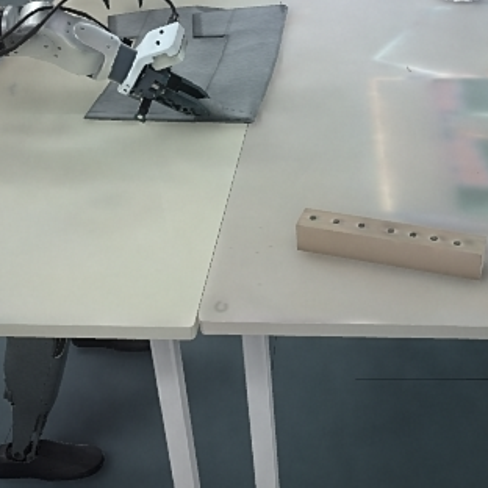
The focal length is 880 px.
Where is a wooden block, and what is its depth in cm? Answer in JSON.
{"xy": [402, 251], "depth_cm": 89.3}
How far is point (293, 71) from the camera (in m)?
1.297
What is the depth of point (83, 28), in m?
1.072
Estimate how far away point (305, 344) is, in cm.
192.4
